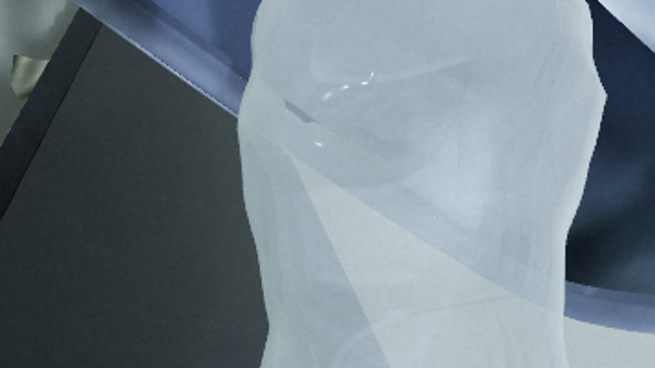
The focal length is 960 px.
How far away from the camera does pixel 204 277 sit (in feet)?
1.13

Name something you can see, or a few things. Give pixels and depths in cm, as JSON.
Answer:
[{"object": "clear bottle", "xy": [489, 118], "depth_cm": 11.7}]

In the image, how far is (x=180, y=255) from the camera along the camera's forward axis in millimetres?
330

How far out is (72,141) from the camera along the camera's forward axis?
280mm

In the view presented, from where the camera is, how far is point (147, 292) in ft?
0.99

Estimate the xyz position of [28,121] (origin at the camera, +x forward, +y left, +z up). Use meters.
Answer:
(0.278, 0.085, 0.018)

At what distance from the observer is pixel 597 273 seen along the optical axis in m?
0.18

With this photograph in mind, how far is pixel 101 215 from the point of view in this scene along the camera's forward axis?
0.29 m

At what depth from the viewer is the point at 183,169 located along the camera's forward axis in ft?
1.14

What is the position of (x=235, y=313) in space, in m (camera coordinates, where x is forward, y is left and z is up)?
(0.363, 0.035, -0.049)

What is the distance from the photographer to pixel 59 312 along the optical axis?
0.26 metres
